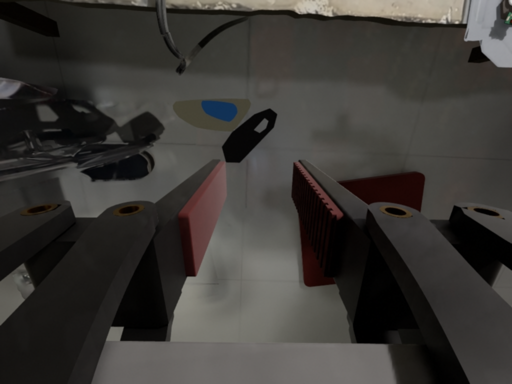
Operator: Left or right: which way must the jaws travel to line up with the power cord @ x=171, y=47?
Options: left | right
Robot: left
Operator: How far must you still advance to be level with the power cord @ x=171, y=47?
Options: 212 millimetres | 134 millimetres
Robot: 134 millimetres
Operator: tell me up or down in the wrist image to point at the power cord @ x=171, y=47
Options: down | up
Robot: up
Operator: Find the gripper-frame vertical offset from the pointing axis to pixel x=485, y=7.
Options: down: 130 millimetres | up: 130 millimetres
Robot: up: 130 millimetres
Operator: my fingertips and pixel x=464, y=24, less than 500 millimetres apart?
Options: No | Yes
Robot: Yes
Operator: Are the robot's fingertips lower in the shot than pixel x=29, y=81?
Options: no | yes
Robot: yes
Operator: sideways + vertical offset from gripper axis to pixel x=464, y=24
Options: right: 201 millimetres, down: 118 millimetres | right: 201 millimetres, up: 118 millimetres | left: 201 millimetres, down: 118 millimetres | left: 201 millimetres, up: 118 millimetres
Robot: right: 201 millimetres, up: 118 millimetres
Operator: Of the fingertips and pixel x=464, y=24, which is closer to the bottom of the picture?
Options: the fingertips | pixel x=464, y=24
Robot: the fingertips
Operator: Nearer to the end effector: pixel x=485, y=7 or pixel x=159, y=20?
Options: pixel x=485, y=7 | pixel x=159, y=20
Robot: pixel x=159, y=20
